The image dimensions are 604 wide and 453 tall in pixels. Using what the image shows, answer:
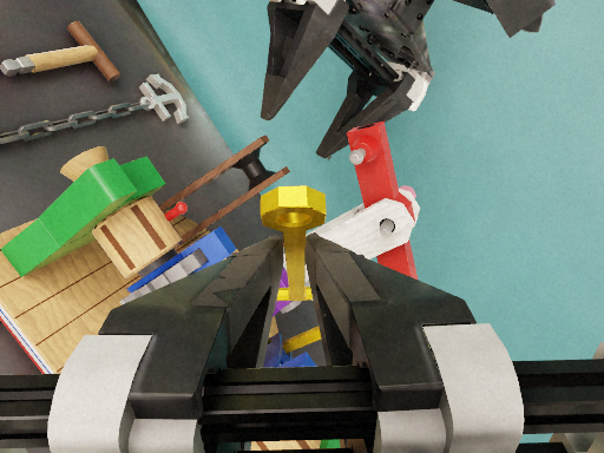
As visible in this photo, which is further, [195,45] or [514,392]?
[195,45]

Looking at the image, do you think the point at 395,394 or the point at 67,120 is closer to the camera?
the point at 395,394

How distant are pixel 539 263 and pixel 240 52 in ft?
1.422

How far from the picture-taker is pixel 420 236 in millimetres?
542

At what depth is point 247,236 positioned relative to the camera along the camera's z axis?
0.534 m

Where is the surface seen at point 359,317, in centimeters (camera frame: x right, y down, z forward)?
(1.1, 1.8, 8.6)

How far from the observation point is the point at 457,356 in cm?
7.6

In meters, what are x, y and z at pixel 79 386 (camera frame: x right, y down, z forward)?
(-0.037, 0.027, 0.073)

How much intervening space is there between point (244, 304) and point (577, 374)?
0.231ft

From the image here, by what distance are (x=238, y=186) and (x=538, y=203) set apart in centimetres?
35.2

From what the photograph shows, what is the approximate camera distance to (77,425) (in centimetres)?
6.9

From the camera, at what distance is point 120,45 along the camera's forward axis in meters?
0.509

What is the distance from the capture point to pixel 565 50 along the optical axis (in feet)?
1.365

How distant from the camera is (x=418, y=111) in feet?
1.602

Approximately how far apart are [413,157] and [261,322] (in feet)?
1.372

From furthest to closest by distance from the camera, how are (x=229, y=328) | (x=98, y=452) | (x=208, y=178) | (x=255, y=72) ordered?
1. (x=255, y=72)
2. (x=208, y=178)
3. (x=229, y=328)
4. (x=98, y=452)

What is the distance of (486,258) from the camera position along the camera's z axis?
521mm
